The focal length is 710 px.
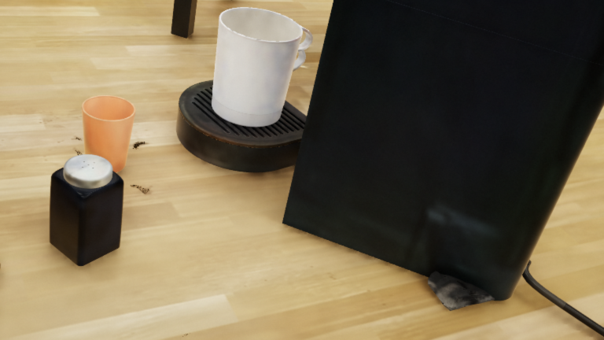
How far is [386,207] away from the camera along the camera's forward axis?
52.2 cm

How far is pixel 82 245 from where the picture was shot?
46.8 cm

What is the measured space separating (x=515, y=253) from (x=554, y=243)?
13.1cm

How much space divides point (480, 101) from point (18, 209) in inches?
13.18

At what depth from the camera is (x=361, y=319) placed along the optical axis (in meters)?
0.490

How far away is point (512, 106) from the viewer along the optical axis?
45.7 centimetres

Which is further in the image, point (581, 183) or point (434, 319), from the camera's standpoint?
point (581, 183)

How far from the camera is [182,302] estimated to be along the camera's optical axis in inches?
18.49

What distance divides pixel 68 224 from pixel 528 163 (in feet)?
1.006

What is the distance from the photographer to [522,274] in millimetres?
543

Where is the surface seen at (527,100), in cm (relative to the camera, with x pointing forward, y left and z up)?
(45.2, -14.4, 4.4)

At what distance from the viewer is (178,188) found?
0.576 m

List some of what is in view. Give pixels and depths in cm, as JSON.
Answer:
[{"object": "white mug", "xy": [259, 53], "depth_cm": 57.9}, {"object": "coffee machine power cord", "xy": [535, 283], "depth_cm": 53.6}, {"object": "small orange cup", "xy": [117, 123], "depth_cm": 54.3}]

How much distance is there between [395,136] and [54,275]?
0.814 ft

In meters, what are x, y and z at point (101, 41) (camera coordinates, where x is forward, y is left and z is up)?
(0.775, 0.220, 0.141)

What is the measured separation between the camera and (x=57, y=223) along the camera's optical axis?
475 millimetres

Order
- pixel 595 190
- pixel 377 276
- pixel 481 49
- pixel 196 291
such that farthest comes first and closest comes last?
pixel 595 190 > pixel 377 276 > pixel 196 291 > pixel 481 49

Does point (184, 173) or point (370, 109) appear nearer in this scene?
point (370, 109)
